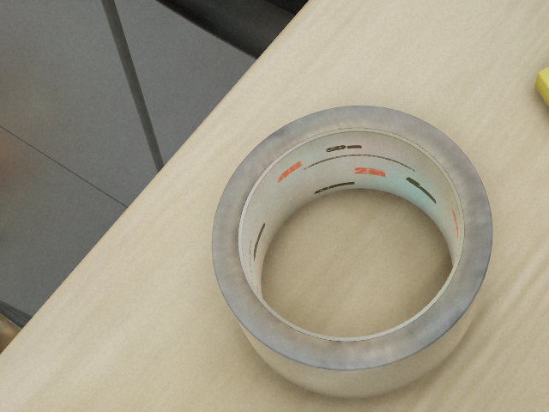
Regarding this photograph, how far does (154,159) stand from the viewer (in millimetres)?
1201

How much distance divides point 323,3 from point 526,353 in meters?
0.173

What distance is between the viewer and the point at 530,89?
367mm

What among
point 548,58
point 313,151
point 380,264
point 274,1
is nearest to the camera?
point 313,151

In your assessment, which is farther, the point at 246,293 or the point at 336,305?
the point at 336,305

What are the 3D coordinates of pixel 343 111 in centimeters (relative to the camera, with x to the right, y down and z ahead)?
(2.4, -3.4, 31.8)

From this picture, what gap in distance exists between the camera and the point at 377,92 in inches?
14.76

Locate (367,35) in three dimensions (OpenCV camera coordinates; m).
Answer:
(0.040, -0.073, 0.386)

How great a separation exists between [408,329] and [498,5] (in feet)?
0.551

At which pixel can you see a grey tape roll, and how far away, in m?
(328, 163), 0.335 m

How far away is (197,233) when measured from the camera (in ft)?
1.180

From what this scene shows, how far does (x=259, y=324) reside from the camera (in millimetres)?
291

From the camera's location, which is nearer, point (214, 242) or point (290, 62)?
point (214, 242)

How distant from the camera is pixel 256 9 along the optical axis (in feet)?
2.294

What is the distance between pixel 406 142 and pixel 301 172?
4.3cm

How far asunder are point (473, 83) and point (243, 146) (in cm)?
9.9

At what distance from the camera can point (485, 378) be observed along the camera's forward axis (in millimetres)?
324

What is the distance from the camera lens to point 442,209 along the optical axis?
32.9 cm
